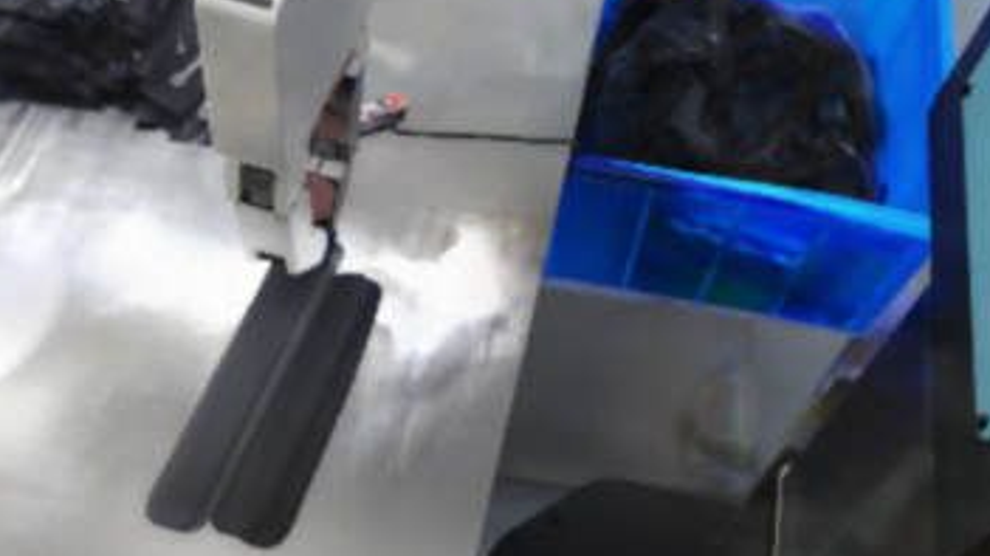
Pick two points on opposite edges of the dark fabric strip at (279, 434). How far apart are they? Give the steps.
Actual size ≈ 19.1 cm
Edge pixels: (229, 535), (360, 273)
Size in pixels = sqrt((360 - 229)^2 + (535 - 273)^2) = 293 px
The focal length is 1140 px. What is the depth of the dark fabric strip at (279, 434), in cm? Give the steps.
Depth = focal length * actual size / size in pixels = 1140 * 19.1 / 293 = 74.3 cm
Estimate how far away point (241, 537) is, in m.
0.665
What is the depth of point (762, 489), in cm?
88.9
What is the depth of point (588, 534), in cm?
136.3
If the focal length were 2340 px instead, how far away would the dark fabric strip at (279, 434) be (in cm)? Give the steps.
Depth = focal length * actual size / size in pixels = 2340 * 19.1 / 293 = 152.5 cm
